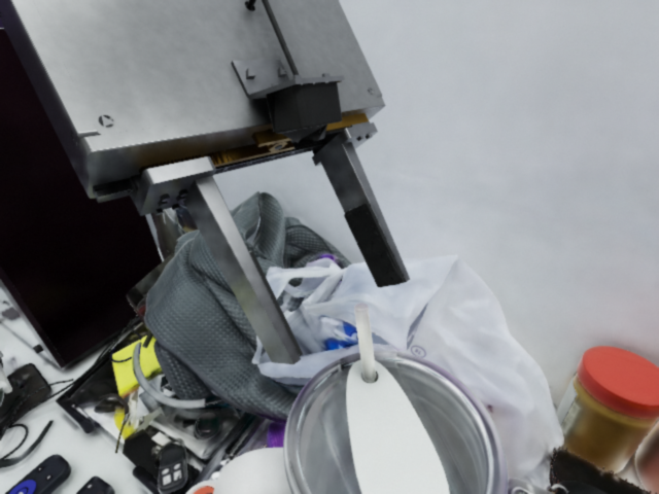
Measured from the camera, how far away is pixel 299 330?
0.407 metres

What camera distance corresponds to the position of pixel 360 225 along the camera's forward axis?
0.665 feet

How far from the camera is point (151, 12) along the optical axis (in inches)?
5.34

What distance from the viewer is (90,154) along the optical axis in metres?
0.112

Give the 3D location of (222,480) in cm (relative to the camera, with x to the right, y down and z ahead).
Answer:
(-5.6, 12.3, 17.6)

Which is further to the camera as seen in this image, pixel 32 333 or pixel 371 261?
pixel 32 333

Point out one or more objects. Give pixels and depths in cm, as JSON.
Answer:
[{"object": "black key fob", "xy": [172, 480], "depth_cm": 34.1}, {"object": "grey curved band", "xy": [137, 371], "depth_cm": 38.7}, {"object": "tumbler", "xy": [410, 447], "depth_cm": 15.3}]

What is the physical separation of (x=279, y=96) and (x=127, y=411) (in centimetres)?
43.1

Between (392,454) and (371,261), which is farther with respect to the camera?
(371,261)

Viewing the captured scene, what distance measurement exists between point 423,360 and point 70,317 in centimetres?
56.7

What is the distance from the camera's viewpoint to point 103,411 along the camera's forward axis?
0.432 m

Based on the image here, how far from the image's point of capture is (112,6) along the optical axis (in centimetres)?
12.7

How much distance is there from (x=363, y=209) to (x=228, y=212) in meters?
0.083

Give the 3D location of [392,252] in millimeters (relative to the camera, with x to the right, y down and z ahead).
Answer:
(37, 3, 195)

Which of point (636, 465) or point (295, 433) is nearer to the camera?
point (295, 433)

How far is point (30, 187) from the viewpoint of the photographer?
17.48 inches

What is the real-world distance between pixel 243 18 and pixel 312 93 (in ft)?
0.219

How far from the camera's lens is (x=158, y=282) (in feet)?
1.504
